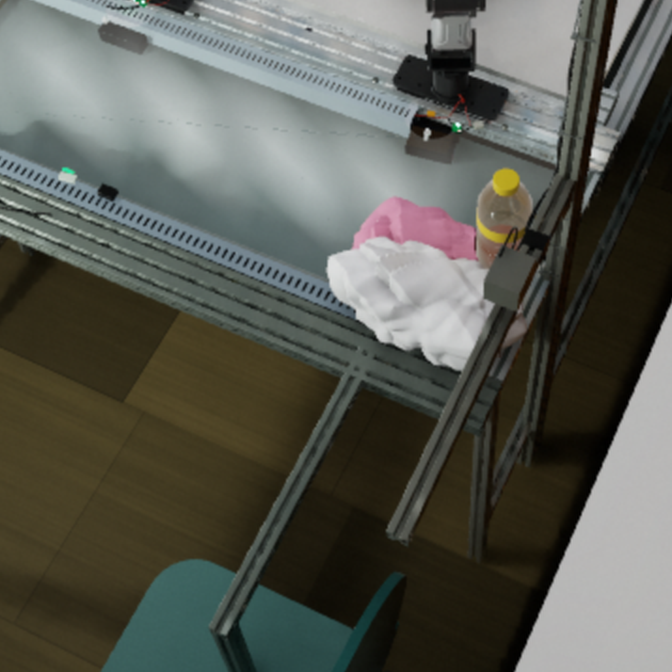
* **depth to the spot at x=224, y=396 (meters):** 3.1
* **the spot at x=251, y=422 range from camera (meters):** 3.1
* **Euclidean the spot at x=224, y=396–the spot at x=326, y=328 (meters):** 0.9
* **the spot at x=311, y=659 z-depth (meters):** 2.4
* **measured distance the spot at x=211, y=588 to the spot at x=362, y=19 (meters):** 1.0
